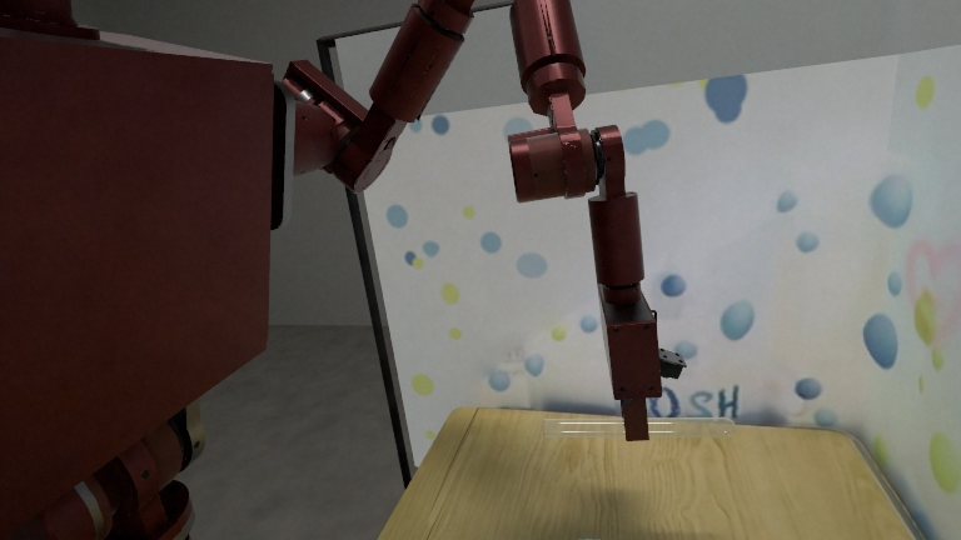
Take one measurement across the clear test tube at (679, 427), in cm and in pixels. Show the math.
Actual size ≈ 8.7 cm
Edges: (648, 427), (735, 427)
Size in pixels = 735 - 648 = 87 px
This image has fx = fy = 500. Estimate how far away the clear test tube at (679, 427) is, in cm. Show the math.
Depth = focal length * actual size / size in pixels = 500 * 8.7 / 87 = 50.0 cm
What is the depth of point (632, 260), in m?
0.473
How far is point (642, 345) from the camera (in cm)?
44.2
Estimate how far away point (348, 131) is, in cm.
68.2
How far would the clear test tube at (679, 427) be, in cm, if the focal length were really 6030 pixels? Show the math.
Depth = focal length * actual size / size in pixels = 6030 * 8.7 / 87 = 603.0 cm
